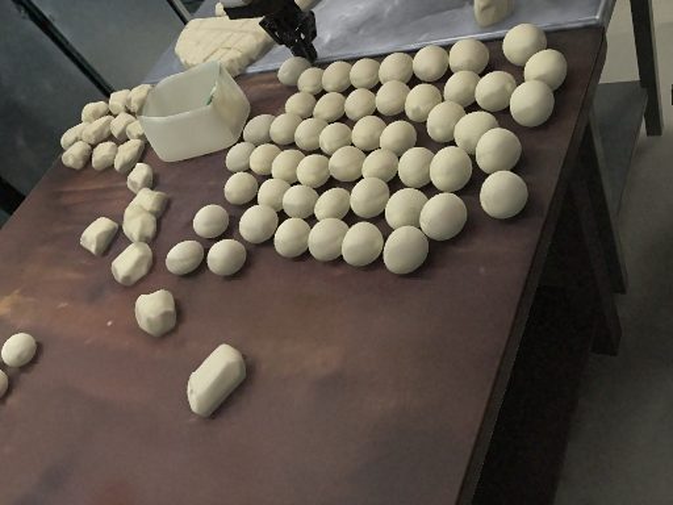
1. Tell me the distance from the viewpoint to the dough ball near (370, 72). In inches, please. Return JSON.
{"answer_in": 38.7}
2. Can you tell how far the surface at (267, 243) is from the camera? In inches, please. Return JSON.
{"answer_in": 35.3}
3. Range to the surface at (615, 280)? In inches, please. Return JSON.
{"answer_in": 56.6}
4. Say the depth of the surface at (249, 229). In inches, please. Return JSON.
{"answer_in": 34.6}
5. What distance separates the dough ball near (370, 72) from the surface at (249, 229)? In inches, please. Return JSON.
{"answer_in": 13.4}
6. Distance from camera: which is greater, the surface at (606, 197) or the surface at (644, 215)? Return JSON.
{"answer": "surface at (644, 215)"}
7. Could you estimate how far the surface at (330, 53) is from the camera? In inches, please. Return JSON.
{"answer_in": 45.1}
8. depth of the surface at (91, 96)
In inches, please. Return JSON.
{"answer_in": 88.8}
